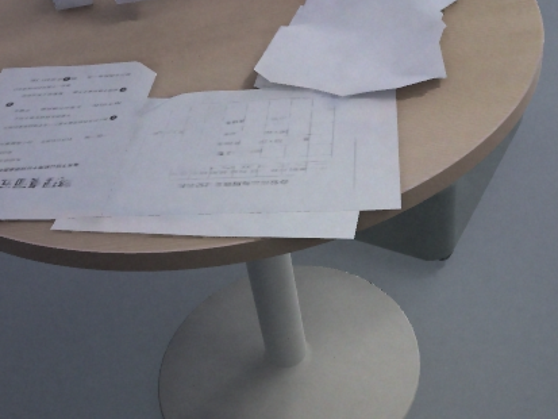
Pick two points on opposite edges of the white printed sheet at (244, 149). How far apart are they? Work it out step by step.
Physical span ≈ 28.9 cm
Edges: (125, 153), (398, 146)
Span in the image = √((398 − 125)² + (153 − 146)²) = 273 px
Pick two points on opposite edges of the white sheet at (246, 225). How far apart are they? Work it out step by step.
Physical span ≈ 29.3 cm
Edges: (53, 225), (356, 225)
Span in the image = 356 − 53 = 303 px
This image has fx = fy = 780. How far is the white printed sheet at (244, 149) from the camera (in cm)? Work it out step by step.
Distance = focal length × physical span ÷ span in the image = 780 × 28.9 ÷ 273 = 82.6 cm
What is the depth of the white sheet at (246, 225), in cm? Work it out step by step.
Distance = focal length × physical span ÷ span in the image = 780 × 29.3 ÷ 303 = 75.4 cm
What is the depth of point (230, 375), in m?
1.466
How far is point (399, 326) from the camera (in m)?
1.534
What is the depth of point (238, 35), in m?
1.015
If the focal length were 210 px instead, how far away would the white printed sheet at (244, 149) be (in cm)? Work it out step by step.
Distance = focal length × physical span ÷ span in the image = 210 × 28.9 ÷ 273 = 22.2 cm
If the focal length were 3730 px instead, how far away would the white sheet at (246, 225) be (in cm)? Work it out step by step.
Distance = focal length × physical span ÷ span in the image = 3730 × 29.3 ÷ 303 = 360.7 cm
